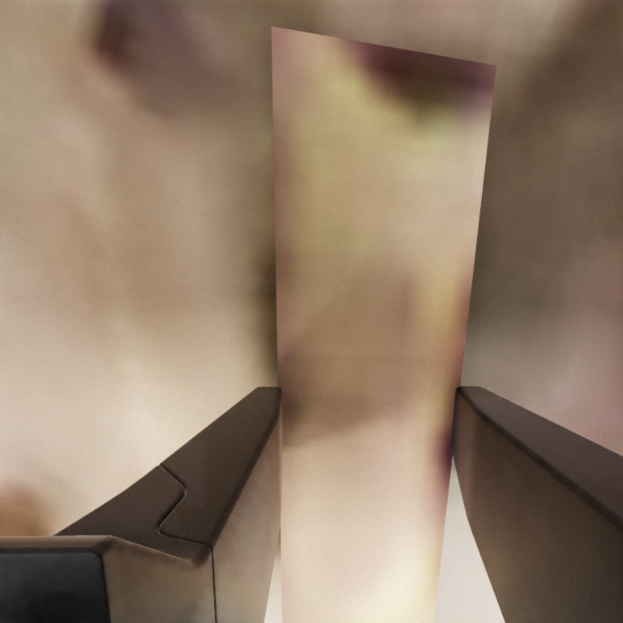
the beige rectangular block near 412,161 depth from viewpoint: 0.09 meters.
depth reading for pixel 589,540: 0.07 meters.
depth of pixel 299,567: 0.12 meters.
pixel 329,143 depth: 0.09 meters.
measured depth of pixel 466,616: 0.17 meters.
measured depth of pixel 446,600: 0.17 meters.
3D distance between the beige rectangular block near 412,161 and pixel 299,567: 0.07 meters.
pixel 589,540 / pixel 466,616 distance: 0.12 meters.
